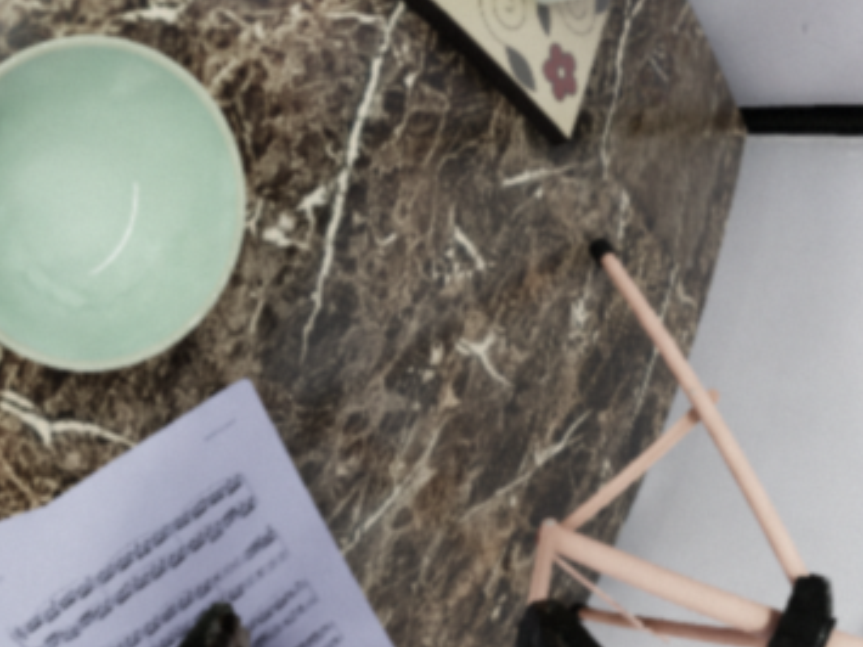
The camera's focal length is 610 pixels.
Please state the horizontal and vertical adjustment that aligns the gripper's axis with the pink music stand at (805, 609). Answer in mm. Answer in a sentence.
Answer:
The planar move that aligns the end effector with the pink music stand at (805, 609) is 234 mm to the right and 172 mm down.
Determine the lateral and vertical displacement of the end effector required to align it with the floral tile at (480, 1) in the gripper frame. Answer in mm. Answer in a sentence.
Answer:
To line the gripper up with the floral tile, it should move 63 mm to the right and 112 mm up.
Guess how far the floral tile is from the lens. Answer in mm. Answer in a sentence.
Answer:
Seen from the camera, the floral tile lies at a depth of 349 mm.
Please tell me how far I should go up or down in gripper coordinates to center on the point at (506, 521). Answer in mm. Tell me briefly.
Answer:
It's 263 mm down.
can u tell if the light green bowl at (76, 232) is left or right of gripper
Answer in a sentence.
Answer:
Relative to the gripper, the light green bowl is on the left.
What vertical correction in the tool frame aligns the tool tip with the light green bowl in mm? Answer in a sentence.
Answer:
In the wrist camera image, the vertical offset of the light green bowl from the gripper's pointing line is 15 mm up.
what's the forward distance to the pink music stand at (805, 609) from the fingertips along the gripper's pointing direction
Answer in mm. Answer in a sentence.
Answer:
Depth-wise, along the approach, the pink music stand at (805, 609) lies in front of the fingers by 95 mm.
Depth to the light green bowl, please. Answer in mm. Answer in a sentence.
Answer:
In camera coordinates, the light green bowl has a depth of 235 mm.
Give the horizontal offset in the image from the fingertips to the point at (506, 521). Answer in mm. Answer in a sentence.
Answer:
The left/right displacement of the point at (506, 521) relative to the tool tip is 101 mm to the right.
